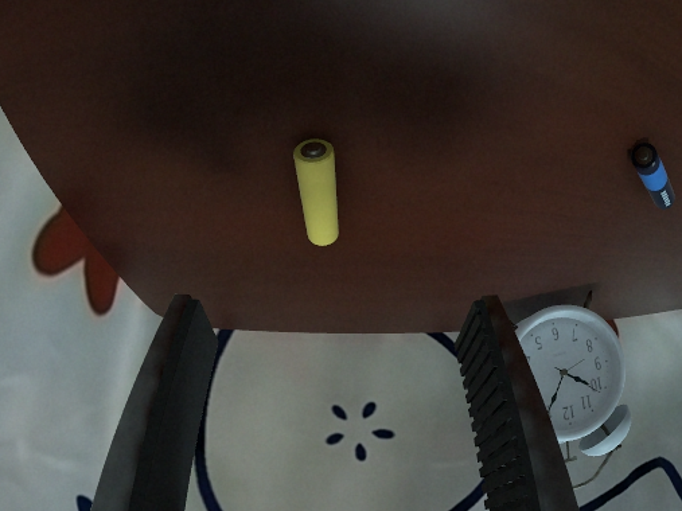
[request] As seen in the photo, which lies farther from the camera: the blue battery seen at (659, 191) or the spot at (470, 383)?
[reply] blue battery seen at (659, 191)
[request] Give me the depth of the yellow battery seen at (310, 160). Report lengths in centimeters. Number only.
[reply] 11.0
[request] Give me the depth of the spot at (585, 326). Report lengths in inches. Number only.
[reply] 8.5
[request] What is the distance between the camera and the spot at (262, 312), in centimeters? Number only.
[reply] 24.8
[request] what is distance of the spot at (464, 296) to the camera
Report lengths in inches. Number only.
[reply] 9.0
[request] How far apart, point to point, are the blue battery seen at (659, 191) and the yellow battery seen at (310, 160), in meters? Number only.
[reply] 0.164
